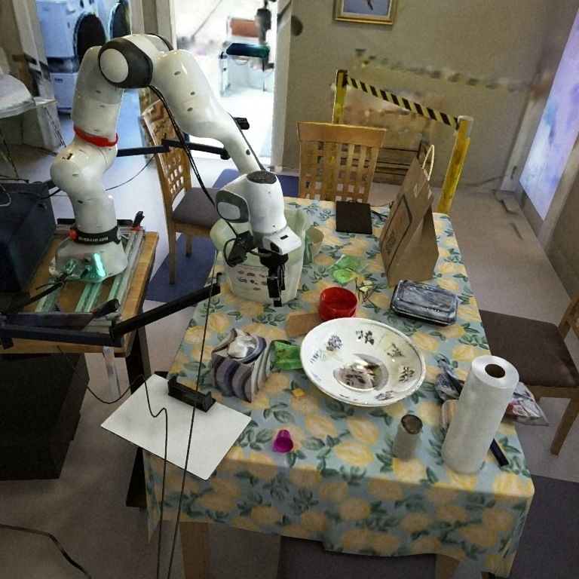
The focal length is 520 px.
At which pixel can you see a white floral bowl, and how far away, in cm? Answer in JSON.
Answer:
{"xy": [384, 360], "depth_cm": 145.4}

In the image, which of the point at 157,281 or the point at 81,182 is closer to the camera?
the point at 81,182

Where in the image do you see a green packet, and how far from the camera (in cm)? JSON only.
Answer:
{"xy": [286, 356], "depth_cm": 143.8}

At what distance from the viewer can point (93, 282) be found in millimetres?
1511

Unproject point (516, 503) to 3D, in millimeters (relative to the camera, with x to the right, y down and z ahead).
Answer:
(510, 481, 1165)

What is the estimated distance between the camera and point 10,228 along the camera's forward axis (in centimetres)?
140.6

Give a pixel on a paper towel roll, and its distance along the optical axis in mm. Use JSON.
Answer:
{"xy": [479, 397], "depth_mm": 1054}

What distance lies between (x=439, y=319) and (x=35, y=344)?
114.5cm

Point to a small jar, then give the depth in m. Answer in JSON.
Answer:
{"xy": [404, 451], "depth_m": 1.189}

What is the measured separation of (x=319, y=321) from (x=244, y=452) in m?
0.516

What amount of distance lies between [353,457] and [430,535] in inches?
11.67

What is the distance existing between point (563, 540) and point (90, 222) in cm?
154.5

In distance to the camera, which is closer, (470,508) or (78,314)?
(470,508)

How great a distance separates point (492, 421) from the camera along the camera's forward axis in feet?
3.544

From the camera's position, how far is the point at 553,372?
1.924 meters

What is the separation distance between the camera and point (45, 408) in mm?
1814

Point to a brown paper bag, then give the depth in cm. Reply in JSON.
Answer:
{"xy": [415, 196], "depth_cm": 167.7}

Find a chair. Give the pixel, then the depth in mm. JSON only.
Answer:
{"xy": [191, 209], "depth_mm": 2705}

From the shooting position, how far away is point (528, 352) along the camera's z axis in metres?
1.994

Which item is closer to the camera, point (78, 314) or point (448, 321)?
point (78, 314)

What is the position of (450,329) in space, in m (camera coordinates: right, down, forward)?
(0.498, 0.123, 1.608)

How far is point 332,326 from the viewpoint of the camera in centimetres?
149.4

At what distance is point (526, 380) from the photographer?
1905mm
